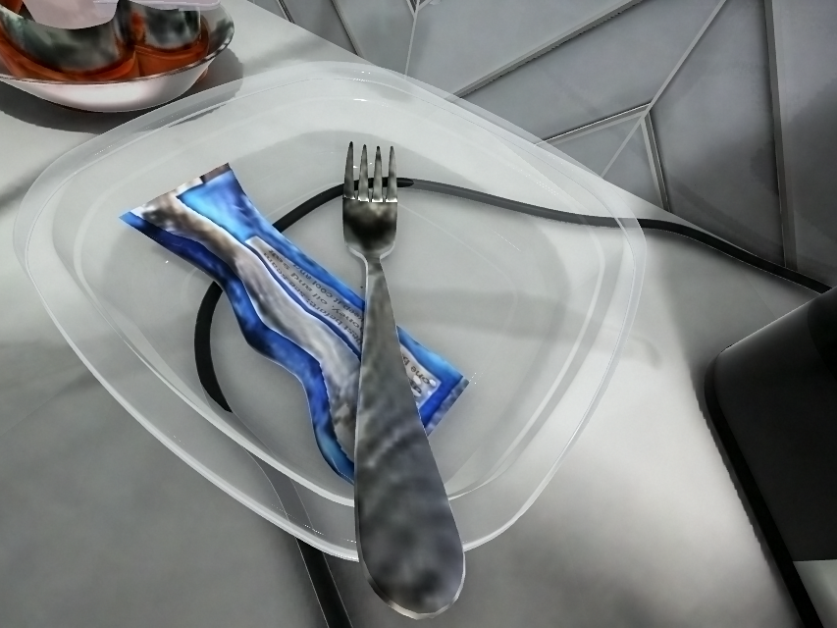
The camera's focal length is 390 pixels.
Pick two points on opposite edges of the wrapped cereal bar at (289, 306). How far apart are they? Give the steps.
True size ~ 4.0 cm
Edges: (247, 342), (329, 273)
Size in pixels = sqrt((329 - 247)**2 + (342 - 273)**2) = 107 px
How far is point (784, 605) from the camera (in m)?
0.117
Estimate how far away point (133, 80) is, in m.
0.174
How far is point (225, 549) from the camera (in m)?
0.105
